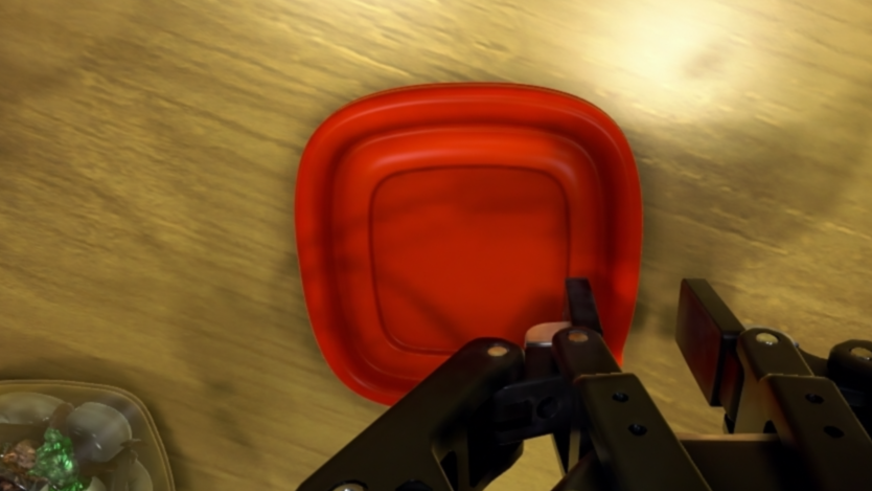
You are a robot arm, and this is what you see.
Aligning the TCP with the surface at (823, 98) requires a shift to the right.
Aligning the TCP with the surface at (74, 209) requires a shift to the left.
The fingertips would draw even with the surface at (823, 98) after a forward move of 1.0 inches.
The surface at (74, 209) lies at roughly 7.3 inches from the camera.
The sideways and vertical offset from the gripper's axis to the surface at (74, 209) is 7.2 inches left and 0.9 inches up.
